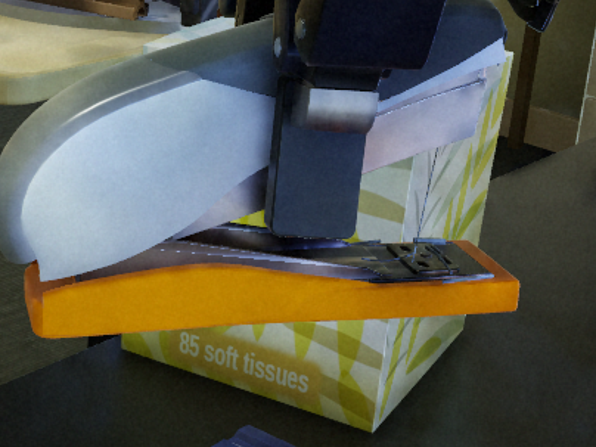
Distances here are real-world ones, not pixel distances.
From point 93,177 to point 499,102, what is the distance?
0.899ft

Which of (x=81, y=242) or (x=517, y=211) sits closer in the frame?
(x=81, y=242)

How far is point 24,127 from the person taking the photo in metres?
0.30

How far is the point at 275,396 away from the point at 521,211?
0.935 ft

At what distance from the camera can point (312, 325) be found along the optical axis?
48.0 cm

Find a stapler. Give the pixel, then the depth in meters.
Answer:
(75, 177), 0.291 meters

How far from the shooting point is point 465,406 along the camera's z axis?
511mm

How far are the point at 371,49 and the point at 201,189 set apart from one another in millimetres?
58

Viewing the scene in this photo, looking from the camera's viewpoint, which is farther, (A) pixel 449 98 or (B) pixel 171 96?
(A) pixel 449 98

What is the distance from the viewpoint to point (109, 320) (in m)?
0.30

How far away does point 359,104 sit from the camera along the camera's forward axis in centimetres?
28.5

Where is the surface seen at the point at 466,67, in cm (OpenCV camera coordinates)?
(4.1, -3.8, 30.8)

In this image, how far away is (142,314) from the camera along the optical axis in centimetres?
30.0

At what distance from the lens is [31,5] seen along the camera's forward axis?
0.92 metres

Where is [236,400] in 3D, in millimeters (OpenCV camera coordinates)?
(-24, 69, 495)

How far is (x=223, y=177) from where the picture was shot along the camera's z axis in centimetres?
30.1

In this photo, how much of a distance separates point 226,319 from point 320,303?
2.4cm

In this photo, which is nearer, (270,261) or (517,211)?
(270,261)
